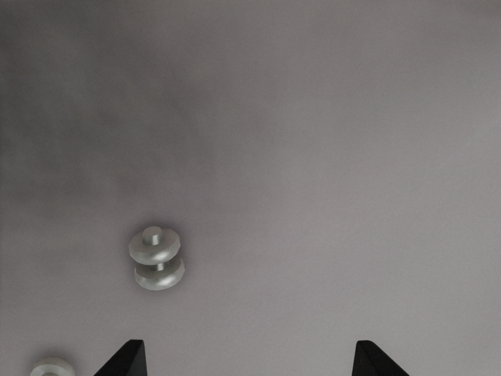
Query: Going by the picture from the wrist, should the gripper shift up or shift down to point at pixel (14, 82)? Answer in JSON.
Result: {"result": "up"}
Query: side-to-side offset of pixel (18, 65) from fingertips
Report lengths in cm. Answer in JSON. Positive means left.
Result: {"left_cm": 5.2}
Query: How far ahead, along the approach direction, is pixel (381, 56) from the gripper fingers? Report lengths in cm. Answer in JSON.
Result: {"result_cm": 4.3}
